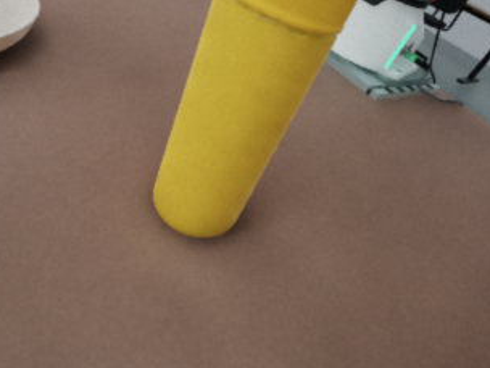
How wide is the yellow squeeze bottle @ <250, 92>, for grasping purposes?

0.056 metres

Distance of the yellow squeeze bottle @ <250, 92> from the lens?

0.158 metres

